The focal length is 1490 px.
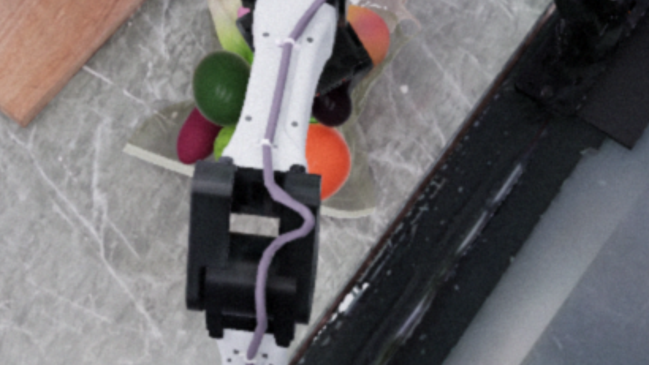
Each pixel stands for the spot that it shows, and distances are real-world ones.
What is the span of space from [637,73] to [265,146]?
65.3 centimetres

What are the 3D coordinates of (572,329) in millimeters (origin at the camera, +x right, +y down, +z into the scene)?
(245, 146, 1476)

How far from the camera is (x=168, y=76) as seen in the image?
1.591 m

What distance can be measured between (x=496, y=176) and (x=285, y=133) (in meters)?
0.513

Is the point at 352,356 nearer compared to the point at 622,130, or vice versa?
the point at 352,356

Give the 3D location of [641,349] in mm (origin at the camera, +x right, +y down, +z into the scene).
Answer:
(313, 165, 1470)

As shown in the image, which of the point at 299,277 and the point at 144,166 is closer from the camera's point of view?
the point at 299,277

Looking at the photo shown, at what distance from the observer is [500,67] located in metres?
1.597

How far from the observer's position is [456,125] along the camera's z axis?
1.568 m

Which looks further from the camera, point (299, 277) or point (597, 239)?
point (597, 239)

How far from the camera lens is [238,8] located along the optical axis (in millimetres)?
1520

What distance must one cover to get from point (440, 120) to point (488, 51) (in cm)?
9.9

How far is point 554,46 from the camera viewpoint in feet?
5.223

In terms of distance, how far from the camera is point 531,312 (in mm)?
1482

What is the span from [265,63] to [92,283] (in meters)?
0.463

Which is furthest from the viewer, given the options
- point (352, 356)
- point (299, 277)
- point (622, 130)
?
point (622, 130)

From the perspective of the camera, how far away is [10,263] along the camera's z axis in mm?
1503

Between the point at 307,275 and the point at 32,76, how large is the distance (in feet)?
2.023

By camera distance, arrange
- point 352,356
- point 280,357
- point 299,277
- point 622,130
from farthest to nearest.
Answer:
1. point 622,130
2. point 352,356
3. point 280,357
4. point 299,277

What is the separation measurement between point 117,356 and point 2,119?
29.4 cm

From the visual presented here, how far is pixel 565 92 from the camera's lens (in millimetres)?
1569

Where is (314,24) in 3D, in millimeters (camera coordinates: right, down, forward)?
(-8, -121, 1144)

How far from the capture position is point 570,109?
5.122 feet
